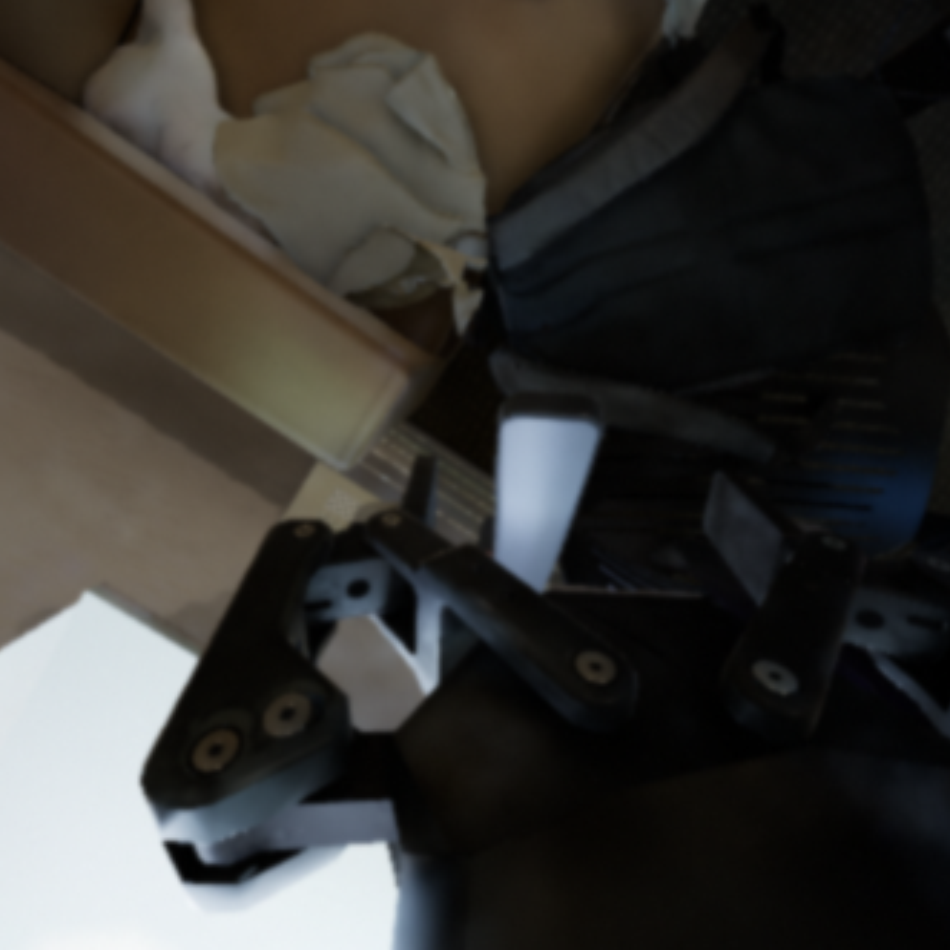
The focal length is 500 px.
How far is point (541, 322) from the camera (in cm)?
57.2
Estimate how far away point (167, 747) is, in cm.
6.3
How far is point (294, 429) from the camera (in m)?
0.40
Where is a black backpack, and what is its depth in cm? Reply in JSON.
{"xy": [664, 213], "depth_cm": 53.5}
